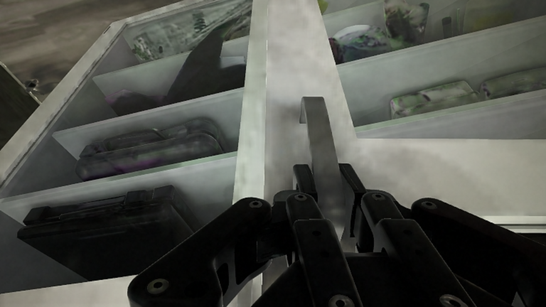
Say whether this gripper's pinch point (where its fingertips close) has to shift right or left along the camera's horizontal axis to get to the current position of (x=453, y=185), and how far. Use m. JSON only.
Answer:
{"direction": "right", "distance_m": 0.080}

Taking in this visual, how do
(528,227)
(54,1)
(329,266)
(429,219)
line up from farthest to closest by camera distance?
1. (54,1)
2. (528,227)
3. (429,219)
4. (329,266)

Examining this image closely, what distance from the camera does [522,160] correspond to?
0.652 ft

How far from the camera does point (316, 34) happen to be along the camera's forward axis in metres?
0.325

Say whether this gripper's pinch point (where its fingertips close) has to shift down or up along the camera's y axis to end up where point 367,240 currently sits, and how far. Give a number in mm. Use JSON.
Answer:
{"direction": "down", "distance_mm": 21}

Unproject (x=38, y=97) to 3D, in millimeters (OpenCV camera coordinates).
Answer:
(-1152, -277, 1525)

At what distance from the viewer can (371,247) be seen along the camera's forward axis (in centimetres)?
12.8

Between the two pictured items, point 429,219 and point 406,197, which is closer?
point 429,219

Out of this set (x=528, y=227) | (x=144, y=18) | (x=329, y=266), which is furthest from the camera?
(x=144, y=18)

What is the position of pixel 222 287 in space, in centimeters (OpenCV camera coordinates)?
(-1.7, 4.6, 10.6)

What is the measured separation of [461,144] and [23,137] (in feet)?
2.669

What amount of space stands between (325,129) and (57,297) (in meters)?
0.383

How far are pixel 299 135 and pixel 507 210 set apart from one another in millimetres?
126

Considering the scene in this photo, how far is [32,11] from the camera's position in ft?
4.064

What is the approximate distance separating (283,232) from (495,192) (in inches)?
5.43

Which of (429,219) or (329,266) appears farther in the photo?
(429,219)

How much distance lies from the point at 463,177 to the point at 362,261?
131 millimetres

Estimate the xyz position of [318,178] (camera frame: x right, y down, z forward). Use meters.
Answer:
(0.022, 0.012, 0.152)

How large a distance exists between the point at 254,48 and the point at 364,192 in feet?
1.962

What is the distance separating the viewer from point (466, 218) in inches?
4.42

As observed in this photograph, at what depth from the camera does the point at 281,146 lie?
0.205m

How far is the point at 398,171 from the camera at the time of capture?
190 mm

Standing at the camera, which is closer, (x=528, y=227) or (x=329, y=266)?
(x=329, y=266)

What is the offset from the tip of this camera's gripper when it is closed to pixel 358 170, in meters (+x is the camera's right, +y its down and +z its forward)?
(0.026, -0.005, 0.019)

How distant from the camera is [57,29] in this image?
4.231ft

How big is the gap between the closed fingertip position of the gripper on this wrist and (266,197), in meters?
0.032

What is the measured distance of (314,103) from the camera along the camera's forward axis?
196 mm
